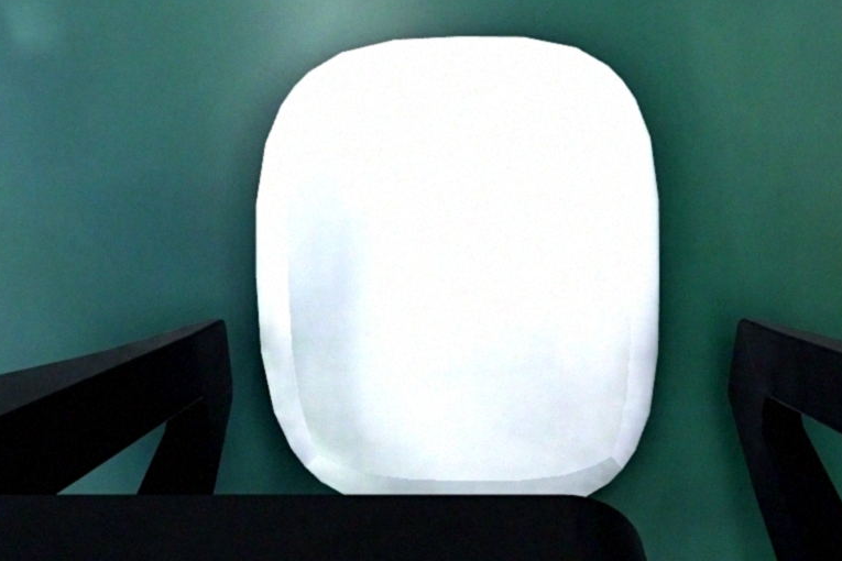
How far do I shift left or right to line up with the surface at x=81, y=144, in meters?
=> About 0.071 m to the left.
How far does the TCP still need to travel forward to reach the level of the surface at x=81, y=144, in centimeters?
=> Close to 3.0 cm.
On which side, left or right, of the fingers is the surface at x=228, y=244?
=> Going by the photo, left.
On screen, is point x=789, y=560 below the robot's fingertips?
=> Yes.
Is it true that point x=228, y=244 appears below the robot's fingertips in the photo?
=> No.
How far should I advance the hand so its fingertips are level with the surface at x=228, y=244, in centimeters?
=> About 2.4 cm, forward only.
